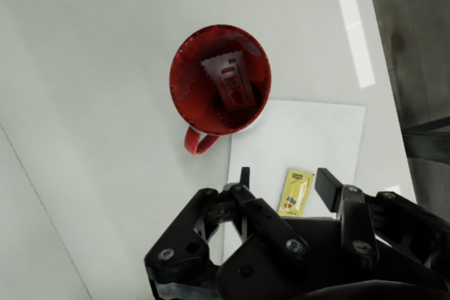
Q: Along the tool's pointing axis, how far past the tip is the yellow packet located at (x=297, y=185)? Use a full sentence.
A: Only counting the approach direction, the yellow packet located at (x=297, y=185) is forward of the fingertip plane by 8.3 centimetres.
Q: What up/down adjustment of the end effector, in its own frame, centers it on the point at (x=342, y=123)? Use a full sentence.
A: For the arm to point straight at the point at (x=342, y=123), its up/down shift in gripper coordinates is 3.2 centimetres up.
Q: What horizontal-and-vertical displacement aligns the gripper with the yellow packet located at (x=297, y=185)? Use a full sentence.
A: To point right at the yellow packet located at (x=297, y=185), I need to shift 4.1 centimetres to the right and 5.5 centimetres down.
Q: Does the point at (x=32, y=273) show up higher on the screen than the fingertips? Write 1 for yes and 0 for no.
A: 0.
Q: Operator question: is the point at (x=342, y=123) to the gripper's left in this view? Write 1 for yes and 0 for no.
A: 0
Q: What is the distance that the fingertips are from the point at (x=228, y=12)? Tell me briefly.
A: Distance from the fingertips to the point at (x=228, y=12): 23.4 centimetres.
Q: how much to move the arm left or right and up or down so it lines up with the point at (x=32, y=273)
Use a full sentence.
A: To aim the arm at the point at (x=32, y=273), jog it 37.7 centimetres to the left and 19.8 centimetres down.
